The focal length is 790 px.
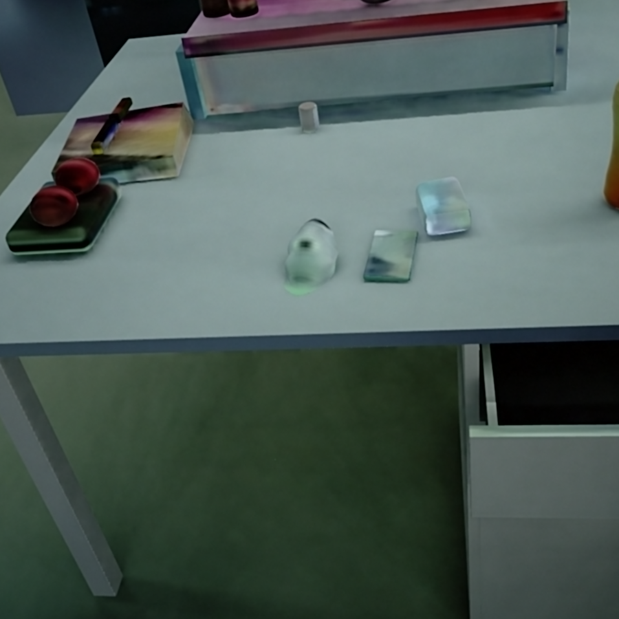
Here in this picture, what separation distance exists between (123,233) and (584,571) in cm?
91.3

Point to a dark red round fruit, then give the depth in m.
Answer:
(56, 198), 1.203 m

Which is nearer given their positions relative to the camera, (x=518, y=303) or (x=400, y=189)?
(x=518, y=303)

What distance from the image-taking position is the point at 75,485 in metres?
1.459

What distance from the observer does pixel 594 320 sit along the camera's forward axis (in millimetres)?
955

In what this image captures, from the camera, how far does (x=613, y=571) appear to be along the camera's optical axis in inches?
49.41

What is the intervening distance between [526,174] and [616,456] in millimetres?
534

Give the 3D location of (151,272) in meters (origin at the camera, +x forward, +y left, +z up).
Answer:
(1.170, 0.235, 0.055)

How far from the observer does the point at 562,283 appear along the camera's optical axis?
101.9 centimetres

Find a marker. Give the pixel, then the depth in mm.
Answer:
(103,132), 1447 mm

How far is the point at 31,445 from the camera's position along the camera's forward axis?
134.3 centimetres

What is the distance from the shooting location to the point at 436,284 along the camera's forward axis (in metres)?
1.053

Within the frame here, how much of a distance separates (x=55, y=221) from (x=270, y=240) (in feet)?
1.086

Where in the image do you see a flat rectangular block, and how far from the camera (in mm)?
(389,253), 1110 mm

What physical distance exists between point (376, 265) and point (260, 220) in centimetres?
24.2

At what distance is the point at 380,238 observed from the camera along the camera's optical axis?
1.144 metres

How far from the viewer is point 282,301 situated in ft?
3.513

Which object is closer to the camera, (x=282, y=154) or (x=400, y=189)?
(x=400, y=189)

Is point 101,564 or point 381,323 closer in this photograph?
point 381,323

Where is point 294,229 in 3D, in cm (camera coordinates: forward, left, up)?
(121.1, 2.3, 12.3)
